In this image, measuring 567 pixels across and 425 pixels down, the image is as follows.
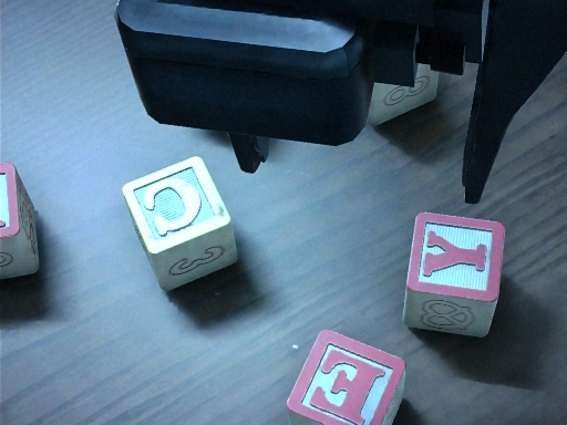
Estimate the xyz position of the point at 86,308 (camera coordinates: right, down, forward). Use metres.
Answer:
(-0.070, 0.034, 0.419)

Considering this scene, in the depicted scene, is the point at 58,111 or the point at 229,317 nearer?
the point at 229,317

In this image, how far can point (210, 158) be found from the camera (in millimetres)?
446

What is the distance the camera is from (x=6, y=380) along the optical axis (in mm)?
407

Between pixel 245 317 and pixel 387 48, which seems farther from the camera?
pixel 245 317

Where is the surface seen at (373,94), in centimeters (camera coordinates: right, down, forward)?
(3.3, -4.3, 43.1)

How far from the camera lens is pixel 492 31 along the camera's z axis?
248 mm

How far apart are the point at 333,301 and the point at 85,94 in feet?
0.434

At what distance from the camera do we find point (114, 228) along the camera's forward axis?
1.423 feet

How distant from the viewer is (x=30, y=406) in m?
0.402

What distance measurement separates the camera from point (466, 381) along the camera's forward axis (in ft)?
1.310

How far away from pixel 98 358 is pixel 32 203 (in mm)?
69

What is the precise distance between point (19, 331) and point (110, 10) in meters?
0.144

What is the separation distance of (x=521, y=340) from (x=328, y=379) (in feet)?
0.252

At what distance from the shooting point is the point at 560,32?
24.3cm

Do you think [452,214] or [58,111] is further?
[58,111]

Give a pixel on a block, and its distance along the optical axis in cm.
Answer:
[197, 228], 39.8 cm

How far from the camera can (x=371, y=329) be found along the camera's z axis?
0.410 m
